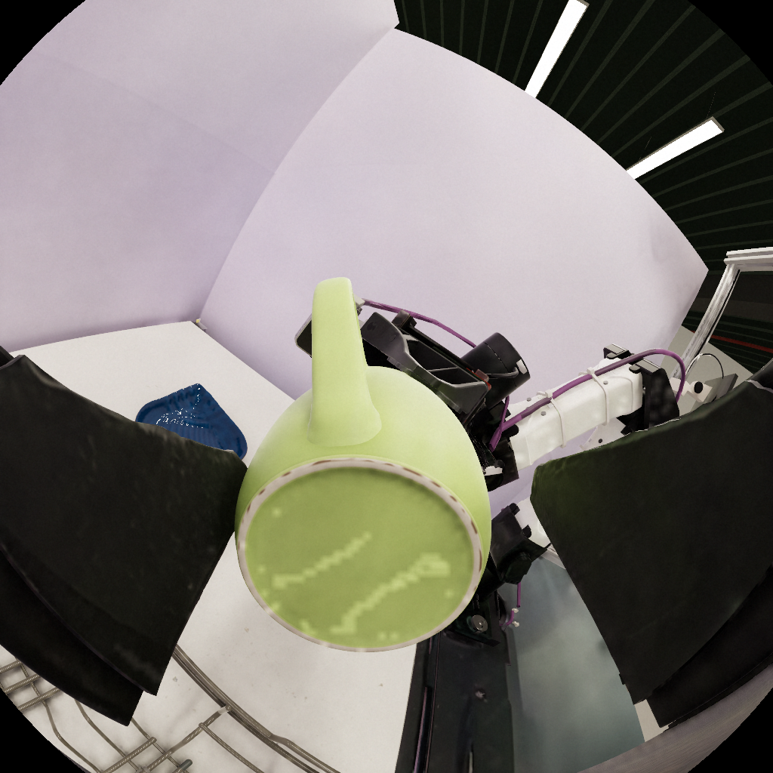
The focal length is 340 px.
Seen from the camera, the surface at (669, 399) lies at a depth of 30cm.
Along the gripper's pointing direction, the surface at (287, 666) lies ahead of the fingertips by 4cm.
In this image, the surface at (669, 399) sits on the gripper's right.
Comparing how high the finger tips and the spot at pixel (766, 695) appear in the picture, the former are higher.
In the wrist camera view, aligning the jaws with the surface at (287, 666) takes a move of 10cm left and 29cm down.
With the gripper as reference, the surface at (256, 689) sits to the left.
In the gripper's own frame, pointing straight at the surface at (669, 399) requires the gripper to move down.
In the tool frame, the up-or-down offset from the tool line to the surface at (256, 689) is 28cm down.
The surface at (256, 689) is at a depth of 20cm.
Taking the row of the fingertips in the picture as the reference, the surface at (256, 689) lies below it.
